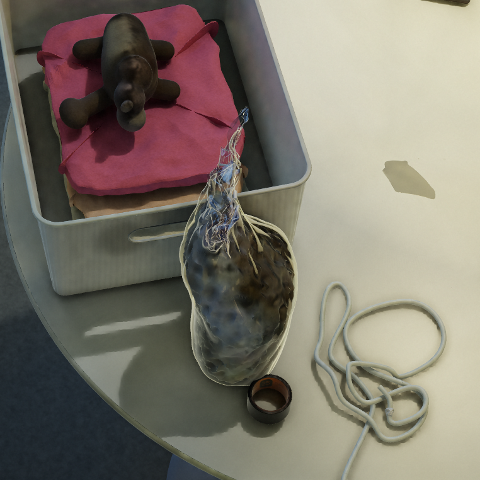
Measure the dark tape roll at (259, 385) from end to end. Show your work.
True span ≈ 5.1 cm
Edges: (265, 423), (272, 374)
Span in pixels = √((272 - 265)² + (423 - 374)²) = 49 px
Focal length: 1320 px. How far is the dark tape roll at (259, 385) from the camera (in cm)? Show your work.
Distance from the camera = focal length · true span / span in pixels = 1320 · 5.1 / 49 = 137.4 cm
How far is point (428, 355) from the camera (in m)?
1.42
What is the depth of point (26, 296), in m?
2.73
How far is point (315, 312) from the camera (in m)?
1.45
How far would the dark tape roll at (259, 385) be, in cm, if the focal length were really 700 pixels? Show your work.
Distance from the camera = focal length · true span / span in pixels = 700 · 5.1 / 49 = 72.9 cm
